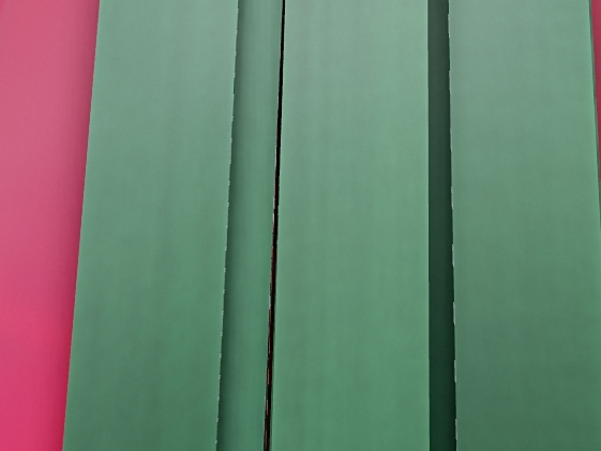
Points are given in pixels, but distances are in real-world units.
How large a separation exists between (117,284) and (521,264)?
0.140 feet

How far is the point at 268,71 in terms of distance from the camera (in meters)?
0.13

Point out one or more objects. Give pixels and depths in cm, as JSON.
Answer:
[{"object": "green strip", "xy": [331, 229], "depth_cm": 11.6}]

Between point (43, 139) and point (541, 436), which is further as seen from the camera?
point (43, 139)

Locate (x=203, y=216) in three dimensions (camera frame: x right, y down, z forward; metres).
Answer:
(-0.010, -0.001, 0.120)

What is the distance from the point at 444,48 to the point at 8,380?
0.205ft

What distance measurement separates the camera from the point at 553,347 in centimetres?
11.5

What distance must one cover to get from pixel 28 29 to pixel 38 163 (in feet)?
0.06

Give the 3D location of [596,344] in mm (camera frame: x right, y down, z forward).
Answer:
(31, 12, 115)

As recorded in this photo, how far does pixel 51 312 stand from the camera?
12.9 centimetres

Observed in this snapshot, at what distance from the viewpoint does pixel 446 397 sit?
0.392ft

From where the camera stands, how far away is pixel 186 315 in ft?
0.39

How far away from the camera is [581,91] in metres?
0.12

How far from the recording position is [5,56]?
0.446 ft

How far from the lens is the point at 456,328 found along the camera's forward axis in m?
0.12
